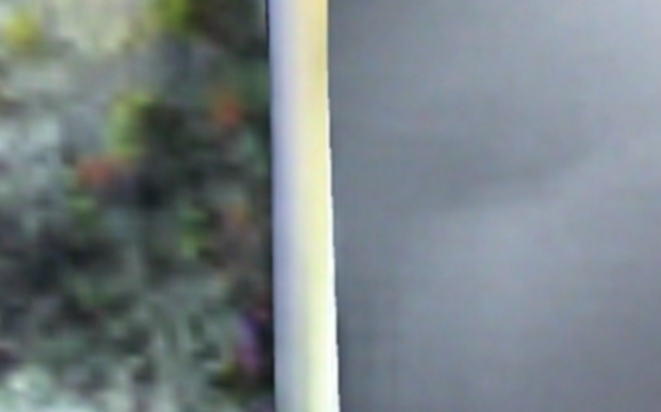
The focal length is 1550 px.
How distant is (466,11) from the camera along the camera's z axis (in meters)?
0.17

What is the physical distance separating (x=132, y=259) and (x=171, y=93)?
0.058 feet

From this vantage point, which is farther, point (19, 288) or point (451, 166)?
point (451, 166)

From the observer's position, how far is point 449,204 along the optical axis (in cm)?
18.3

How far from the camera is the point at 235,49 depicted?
0.439 ft

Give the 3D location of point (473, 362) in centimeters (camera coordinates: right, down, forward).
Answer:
(1.8, 1.9, 19.1)

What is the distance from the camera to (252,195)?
0.461 ft

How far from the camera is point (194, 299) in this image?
14.7 centimetres

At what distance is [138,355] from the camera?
0.15 metres

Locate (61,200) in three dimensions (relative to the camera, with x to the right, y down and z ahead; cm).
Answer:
(-2.5, 0.0, 14.4)

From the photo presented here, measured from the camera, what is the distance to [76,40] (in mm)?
137

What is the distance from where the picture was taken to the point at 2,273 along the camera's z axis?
14.7 centimetres

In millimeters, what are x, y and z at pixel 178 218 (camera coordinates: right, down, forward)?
(-14, 1, 144)

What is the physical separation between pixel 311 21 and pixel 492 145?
0.09m

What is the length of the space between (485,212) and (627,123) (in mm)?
20

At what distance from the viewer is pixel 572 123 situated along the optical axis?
177 millimetres

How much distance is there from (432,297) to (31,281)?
58 mm

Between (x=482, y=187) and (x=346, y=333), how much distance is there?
2.6 centimetres

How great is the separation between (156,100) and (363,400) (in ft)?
0.23

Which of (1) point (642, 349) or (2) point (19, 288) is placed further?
(1) point (642, 349)
